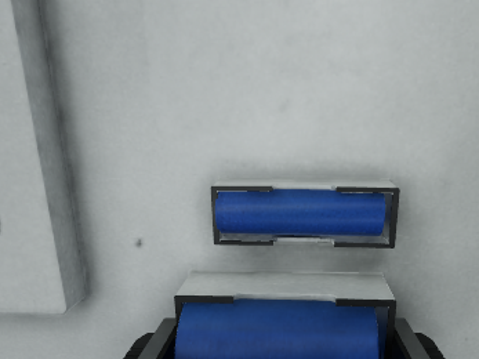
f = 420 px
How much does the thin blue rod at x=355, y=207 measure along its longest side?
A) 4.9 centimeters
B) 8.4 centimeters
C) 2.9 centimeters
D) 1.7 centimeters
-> A
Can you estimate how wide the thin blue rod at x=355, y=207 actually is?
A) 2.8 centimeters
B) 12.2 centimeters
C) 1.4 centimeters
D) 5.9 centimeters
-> C
